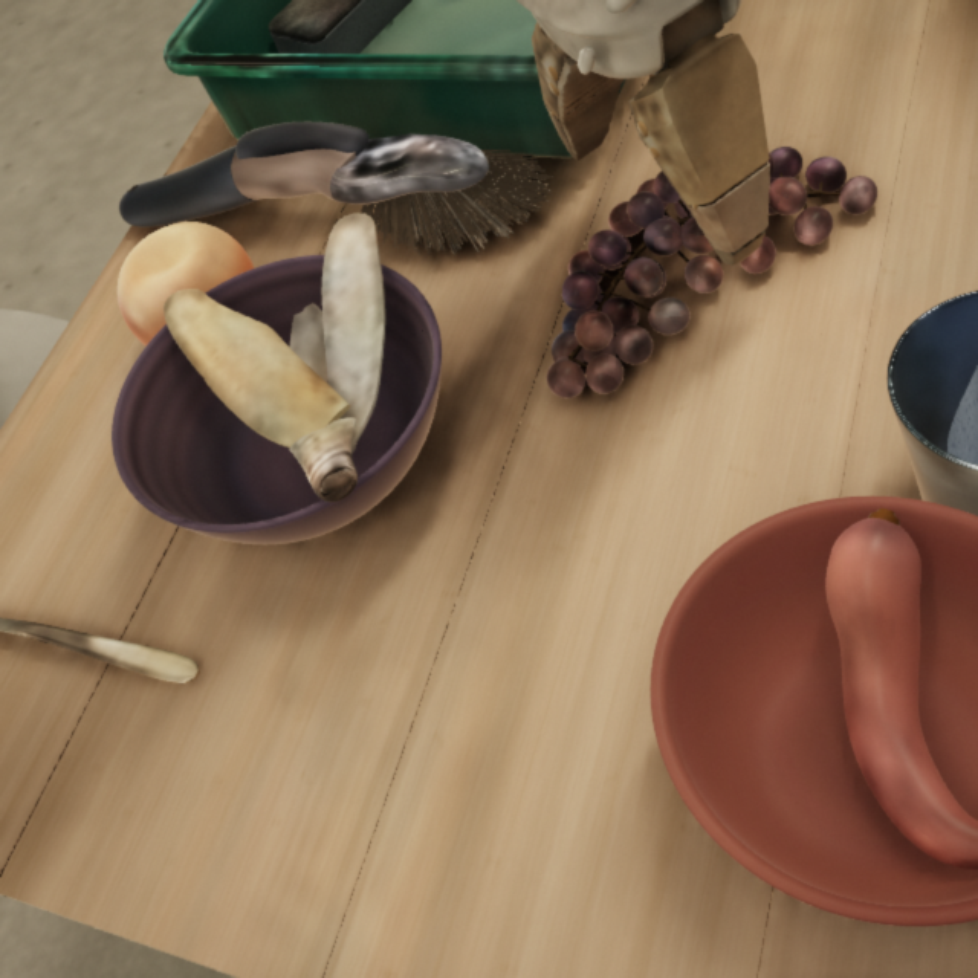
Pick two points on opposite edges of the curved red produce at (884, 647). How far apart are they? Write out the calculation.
Actual span ~ 11.1 cm
Edge pixels: (857, 521), (929, 855)
Apparent span = sqrt((929 - 857)**2 + (855 - 521)**2) = 342 px
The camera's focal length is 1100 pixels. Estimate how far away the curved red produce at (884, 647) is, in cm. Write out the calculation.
Distance from the camera = focal length * actual span / apparent span = 1100 * 11.1 / 342 = 35.7 cm
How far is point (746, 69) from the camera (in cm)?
43.5
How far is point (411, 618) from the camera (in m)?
0.477
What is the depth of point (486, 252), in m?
0.594
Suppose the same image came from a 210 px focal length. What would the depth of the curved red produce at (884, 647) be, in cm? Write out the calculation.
Distance from the camera = focal length * actual span / apparent span = 210 * 11.1 / 342 = 6.8 cm
